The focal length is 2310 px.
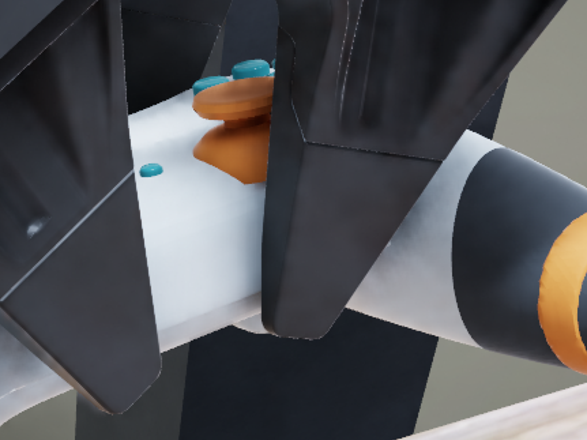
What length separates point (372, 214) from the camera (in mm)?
379

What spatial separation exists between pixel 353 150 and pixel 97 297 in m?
0.06

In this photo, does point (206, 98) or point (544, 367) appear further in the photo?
point (544, 367)

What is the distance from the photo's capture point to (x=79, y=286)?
0.33 m

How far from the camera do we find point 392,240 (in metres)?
0.40

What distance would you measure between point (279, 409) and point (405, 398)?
0.261ft

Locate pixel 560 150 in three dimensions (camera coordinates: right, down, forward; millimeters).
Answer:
(222, -58, 1919)

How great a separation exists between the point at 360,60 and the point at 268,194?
0.088 ft

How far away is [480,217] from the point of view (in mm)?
392

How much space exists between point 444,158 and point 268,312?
0.127ft

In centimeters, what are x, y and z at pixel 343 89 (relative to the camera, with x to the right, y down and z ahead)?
(0.8, -2.1, 36.7)

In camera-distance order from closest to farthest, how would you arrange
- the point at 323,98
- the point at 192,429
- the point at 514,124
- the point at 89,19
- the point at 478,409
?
the point at 89,19, the point at 323,98, the point at 192,429, the point at 478,409, the point at 514,124

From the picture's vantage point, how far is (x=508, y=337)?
39.3 centimetres

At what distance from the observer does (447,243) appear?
393 mm

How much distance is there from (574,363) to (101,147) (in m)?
0.10

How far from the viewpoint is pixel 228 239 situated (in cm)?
37.9

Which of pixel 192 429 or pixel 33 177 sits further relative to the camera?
pixel 192 429

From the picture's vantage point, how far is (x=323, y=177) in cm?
37.1

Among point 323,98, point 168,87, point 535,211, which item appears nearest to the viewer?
point 323,98

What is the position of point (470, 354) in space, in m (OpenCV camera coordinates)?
(0.137, 0.104, 1.788)

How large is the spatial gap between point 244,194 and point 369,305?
0.130 feet

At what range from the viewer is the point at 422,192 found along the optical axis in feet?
1.30

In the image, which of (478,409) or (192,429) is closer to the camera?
(192,429)
